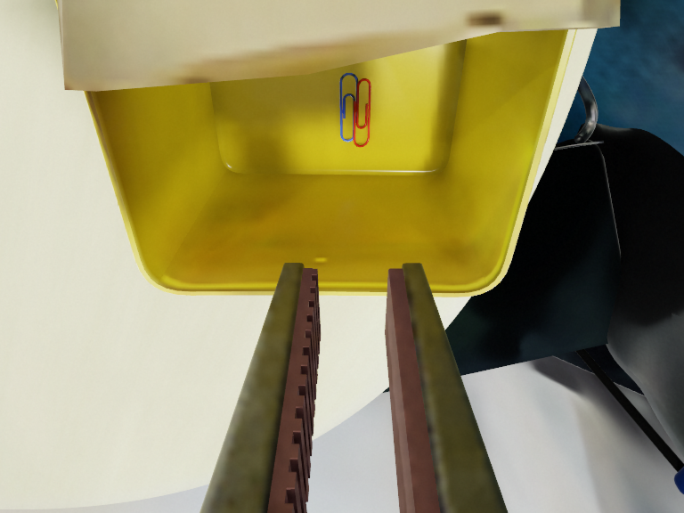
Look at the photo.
Q: How far away does pixel (490, 281) sit from the point where this was shot?
A: 16 centimetres
Q: Which is closer to the gripper's jaws: pixel (511, 232), or the red paper clip seen at (370, 90)?
A: pixel (511, 232)
Q: hmm, pixel (194, 206)... left of my hand or right?
A: left
